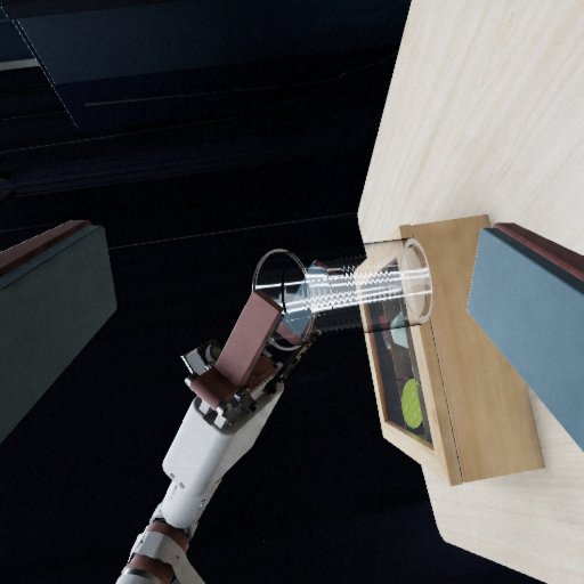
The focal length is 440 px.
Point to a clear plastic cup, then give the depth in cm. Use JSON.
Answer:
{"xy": [317, 300], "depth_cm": 25.4}

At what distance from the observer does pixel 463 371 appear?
390 millimetres

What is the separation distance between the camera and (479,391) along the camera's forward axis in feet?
1.272

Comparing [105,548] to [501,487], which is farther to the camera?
[105,548]

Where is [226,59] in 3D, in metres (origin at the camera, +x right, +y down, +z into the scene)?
(-0.268, -0.948, 1.814)

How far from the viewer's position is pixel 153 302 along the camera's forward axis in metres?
1.958

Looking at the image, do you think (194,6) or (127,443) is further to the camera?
(127,443)

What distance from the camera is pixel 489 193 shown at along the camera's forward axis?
1.326 feet

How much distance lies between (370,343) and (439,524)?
0.331 meters

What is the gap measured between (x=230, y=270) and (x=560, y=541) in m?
1.688

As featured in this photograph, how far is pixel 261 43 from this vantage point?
1.775 metres

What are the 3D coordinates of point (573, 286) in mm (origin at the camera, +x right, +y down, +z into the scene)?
(40, -1, 62)

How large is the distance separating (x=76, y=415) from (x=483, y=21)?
1.922m

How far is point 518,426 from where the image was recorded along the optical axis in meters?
0.385

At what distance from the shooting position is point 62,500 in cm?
170.3

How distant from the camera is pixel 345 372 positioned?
1.904 metres

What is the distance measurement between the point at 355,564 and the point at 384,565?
109 mm

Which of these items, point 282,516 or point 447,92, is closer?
point 447,92
